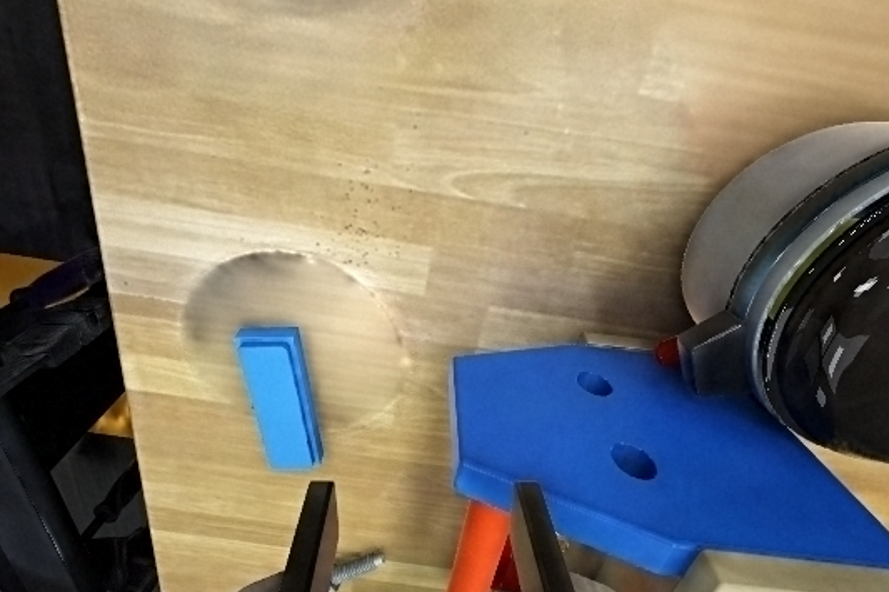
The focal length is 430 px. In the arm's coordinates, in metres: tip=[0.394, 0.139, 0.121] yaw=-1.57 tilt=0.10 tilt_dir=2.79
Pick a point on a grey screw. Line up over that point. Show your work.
Grey screw: at (339, 571)
Spot straight below the gripper: (427, 309)
Gap right in the image ≈ -0.062 m
Gap up in the image ≈ -0.217 m
Image right, in the arm's axes = (cos(yaw), sin(yaw)) = (cos(-1.57), sin(-1.57)) = (0.001, -1.000)
Image up, in the arm's axes = (-sin(yaw), cos(yaw)) = (1.000, 0.001)
Move = gap right · image right + gap up · image up = -0.062 · (0.001, -1.000) + (-0.217) · (1.000, 0.001) = (-0.217, 0.062) m
New position = tip + move = (0.394, 0.139) + (-0.217, 0.062) = (0.177, 0.201) m
Length of the move = √((-0.217)² + 0.062²) = 0.226 m
Lined up to begin with (within 0.02 m)? 0.226 ≥ 0.02, so no
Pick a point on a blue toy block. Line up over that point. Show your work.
Blue toy block: at (284, 371)
Spot straight below the gripper: (427, 309)
Gap right in the image ≈ -0.074 m
Gap up in the image ≈ -0.030 m
Image right, in the arm's axes = (cos(yaw), sin(yaw)) = (cos(-1.57), sin(-1.57)) = (0.001, -1.000)
Image up, in the arm's axes = (-sin(yaw), cos(yaw)) = (1.000, 0.001)
Move = gap right · image right + gap up · image up = -0.074 · (0.001, -1.000) + (-0.030) · (1.000, 0.001) = (-0.030, 0.074) m
New position = tip + move = (0.394, 0.139) + (-0.030, 0.074) = (0.364, 0.213) m
Length of the move = √((-0.030)² + 0.074²) = 0.080 m
Lined up to begin with (within 0.02 m)? 0.080 ≥ 0.02, so no
